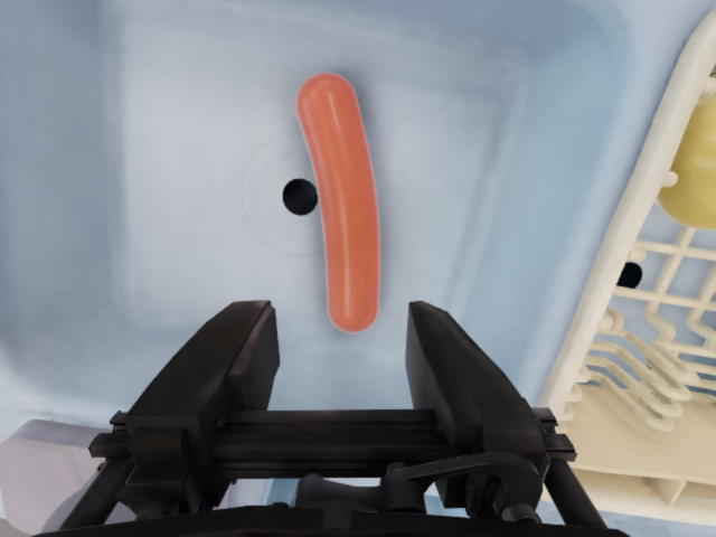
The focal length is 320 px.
> wrist camera: gripper needs up or down to point at the spot at (x=600, y=335)?
down
> Could you tell me how far to the left or right the spot at (x=545, y=138) is from the fingers?
right: 0.081 m
> Which direction, left or right, aligns the end effector with the yellow dish rack @ (x=663, y=443)?
right
> How far are the tips of the gripper jaws from the red toy food @ (x=336, y=154)?
0.070 m
> Does the hand's line of travel pass the spot at (x=399, y=222) at a distance of 0.05 m or less?
yes
> find the forward offset of the yellow dish rack @ (x=663, y=443) from the fingertips along the tool axis
0.008 m
> For alignment with the spot at (x=600, y=335), what lateral step should the arm take?
right: 0.142 m
> How far is the spot at (x=600, y=335) from where the picture was taken?
0.181 m
